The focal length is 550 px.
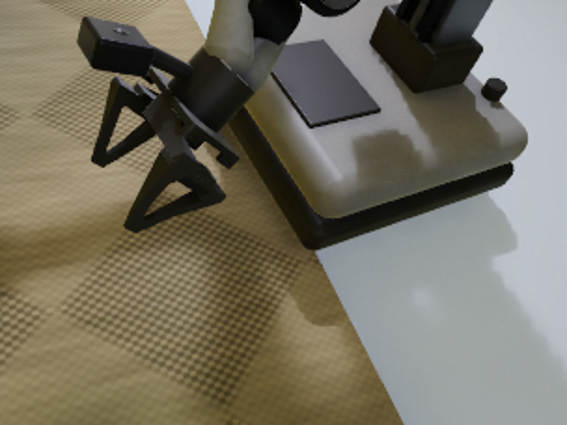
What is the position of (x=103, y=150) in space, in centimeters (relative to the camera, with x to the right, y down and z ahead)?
(-16.1, -5.7, 48.2)

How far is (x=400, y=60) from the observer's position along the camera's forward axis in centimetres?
101.2

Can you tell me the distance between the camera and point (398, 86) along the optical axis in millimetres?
1011

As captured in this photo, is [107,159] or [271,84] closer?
[107,159]

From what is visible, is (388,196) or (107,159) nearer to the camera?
(107,159)

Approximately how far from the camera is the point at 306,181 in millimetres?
863

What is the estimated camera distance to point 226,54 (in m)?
0.413

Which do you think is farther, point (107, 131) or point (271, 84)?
point (271, 84)

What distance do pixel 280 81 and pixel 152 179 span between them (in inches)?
22.55

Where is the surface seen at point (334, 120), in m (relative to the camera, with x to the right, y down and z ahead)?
(0.084, -0.153, 0.905)

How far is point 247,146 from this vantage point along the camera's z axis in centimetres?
99.5

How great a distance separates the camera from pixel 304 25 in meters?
1.061

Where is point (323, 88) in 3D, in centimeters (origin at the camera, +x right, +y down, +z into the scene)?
(6.8, -21.5, 94.6)

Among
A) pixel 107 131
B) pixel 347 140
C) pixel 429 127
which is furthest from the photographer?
pixel 429 127

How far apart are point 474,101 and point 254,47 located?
713 mm

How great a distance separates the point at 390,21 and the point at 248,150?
348 mm

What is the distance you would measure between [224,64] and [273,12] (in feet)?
0.196

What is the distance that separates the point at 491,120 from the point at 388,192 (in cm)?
27.9

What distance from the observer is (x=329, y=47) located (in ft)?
3.356

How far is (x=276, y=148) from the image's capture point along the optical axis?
91.6 centimetres

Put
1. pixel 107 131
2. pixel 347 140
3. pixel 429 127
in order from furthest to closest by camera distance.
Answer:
1. pixel 429 127
2. pixel 347 140
3. pixel 107 131

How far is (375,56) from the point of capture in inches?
41.41

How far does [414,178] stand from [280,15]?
1.724 feet
